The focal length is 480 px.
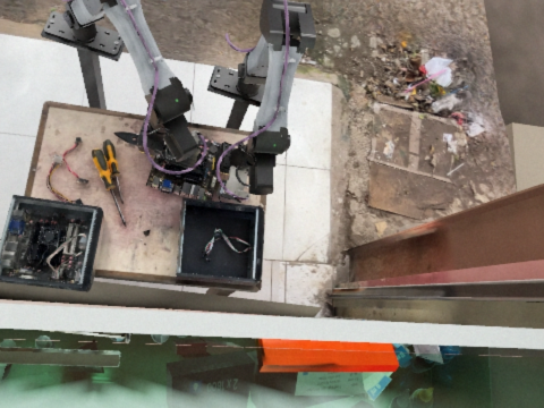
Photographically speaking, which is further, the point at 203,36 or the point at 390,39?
the point at 390,39

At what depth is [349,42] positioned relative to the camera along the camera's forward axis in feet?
7.64

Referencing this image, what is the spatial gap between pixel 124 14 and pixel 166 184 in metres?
0.43

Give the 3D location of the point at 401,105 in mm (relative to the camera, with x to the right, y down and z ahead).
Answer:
(596, -452, 2257)

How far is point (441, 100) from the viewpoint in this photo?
7.540ft

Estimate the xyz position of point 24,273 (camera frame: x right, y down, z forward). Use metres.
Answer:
(-0.564, 0.159, 1.049)

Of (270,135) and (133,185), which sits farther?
(133,185)

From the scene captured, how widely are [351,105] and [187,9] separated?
863 millimetres

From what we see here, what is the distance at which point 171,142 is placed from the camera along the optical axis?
3.284 ft

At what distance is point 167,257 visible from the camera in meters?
1.15

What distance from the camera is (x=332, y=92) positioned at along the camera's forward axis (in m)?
2.14

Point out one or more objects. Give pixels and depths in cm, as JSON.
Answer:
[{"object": "black mini pc case", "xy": [26, 252], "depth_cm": 106.4}, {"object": "long yellow handled screwdriver", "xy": [95, 154], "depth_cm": 114.9}, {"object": "empty black pc case", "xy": [236, 243], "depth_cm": 120.2}]

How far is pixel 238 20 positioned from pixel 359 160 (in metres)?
0.85

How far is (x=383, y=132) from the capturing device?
85.55 inches

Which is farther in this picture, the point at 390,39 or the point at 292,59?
the point at 390,39

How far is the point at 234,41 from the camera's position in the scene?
7.105 ft

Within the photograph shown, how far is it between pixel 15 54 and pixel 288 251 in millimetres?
1328

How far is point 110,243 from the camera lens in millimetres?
1126
